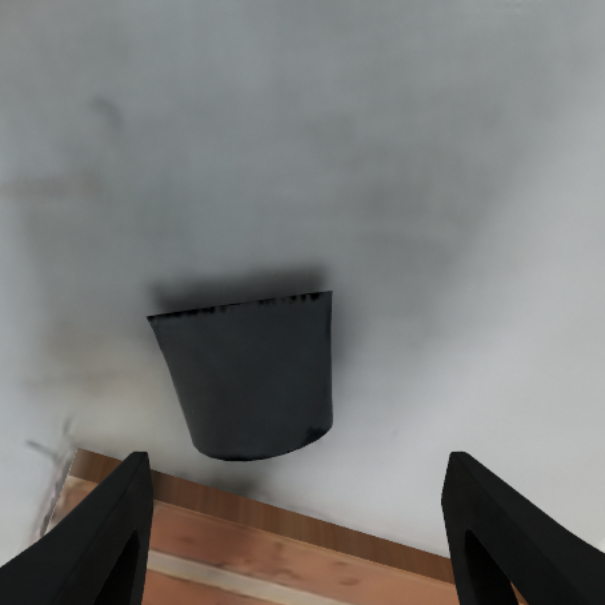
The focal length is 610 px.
**To get the dark sleeve at (213, 355) straight ahead of the gripper, up or down in its camera view?**
That's a move up.

**find the forward offset of the dark sleeve at (213, 355) from the fingertips along the gripper's pointing direction
I need it in cm.**
About 2.4 cm along the axis.

**Looking at the image, does pixel (207, 596) sit to the right of the end effector?**
Nope.

**How far sideways, vertically and forward or back is pixel (177, 317) from the tool tip? I need it in cm.**
Pixel (177, 317) is 2.6 cm left, 2.0 cm up and 2.9 cm forward.

**find the forward offset of pixel (207, 596) from the fingertips along the gripper's pointing direction
I need it in cm.**
Around 3.2 cm to go.

**is the gripper right of the dark sleeve at (213, 355)**
Yep.

**Based on the wrist camera, what up or down move of the end effector aligns it with pixel (207, 596)? I need it in cm.**
Shift 8.4 cm down to line up.

